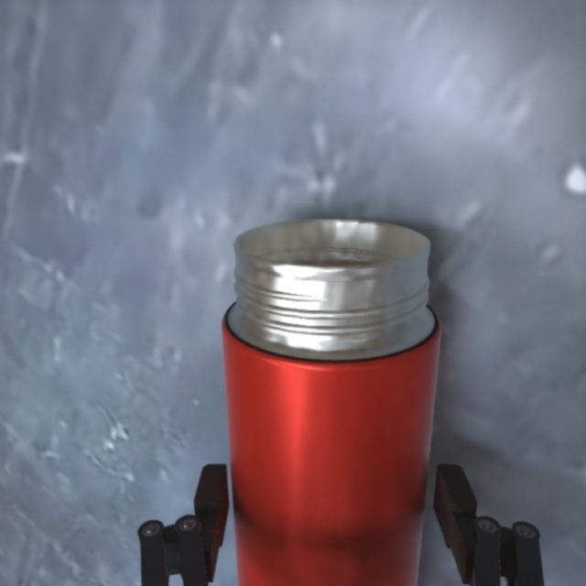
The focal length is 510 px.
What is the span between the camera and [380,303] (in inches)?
5.02

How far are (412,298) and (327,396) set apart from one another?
34 mm

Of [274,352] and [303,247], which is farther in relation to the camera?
[303,247]

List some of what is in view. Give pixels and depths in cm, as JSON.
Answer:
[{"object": "red thermos bottle", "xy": [335, 390], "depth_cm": 12.7}]

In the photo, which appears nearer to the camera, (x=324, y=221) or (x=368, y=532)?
(x=368, y=532)

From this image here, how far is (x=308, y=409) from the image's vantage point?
130 millimetres

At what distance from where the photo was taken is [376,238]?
0.554 ft

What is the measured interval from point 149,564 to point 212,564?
0.065 feet

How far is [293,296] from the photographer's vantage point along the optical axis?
0.13 m

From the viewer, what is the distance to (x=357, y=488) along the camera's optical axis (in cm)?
13.8

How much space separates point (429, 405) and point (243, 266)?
66 millimetres

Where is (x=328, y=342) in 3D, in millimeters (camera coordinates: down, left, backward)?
(13, -9, -128)

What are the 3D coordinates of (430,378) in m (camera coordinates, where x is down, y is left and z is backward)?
(0.024, -0.038, -0.142)

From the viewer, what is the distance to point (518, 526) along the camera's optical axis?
0.15m

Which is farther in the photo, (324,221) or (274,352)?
(324,221)

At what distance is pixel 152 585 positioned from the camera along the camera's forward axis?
5.09 inches

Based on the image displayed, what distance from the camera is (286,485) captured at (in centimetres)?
14.1

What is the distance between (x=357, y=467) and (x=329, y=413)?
19 mm
